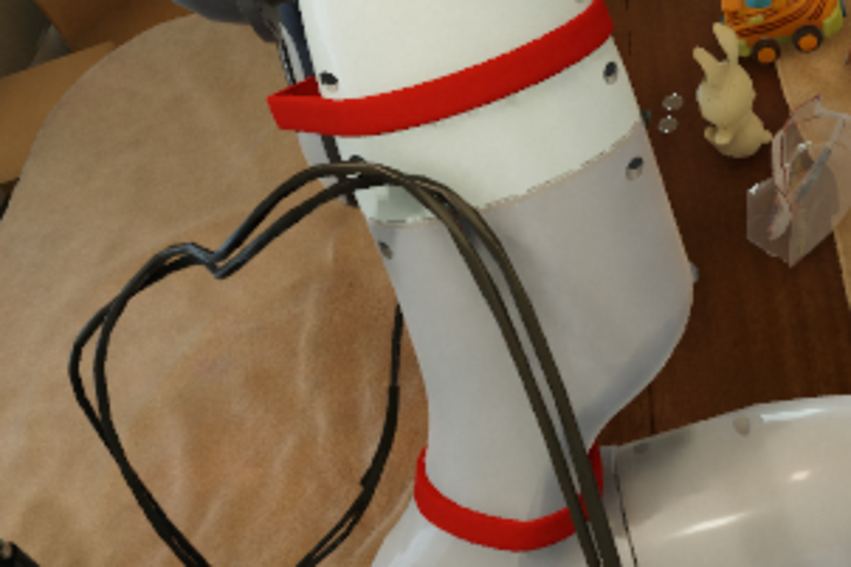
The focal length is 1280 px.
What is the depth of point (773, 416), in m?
0.529
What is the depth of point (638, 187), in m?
0.454
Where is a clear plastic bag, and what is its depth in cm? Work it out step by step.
Position in the image: (810, 198)
Endpoints: (761, 248), (849, 116)
Size in pixels = √((849 − 761)² + (248 − 116)²) = 159 px
Actual size ≈ 13.8 cm
Distance = focal length × actual size ÷ size in pixels = 1280 × 13.8 ÷ 159 = 111.1 cm
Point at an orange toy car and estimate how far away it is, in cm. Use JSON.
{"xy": [821, 9], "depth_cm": 127.7}
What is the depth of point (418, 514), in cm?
52.0
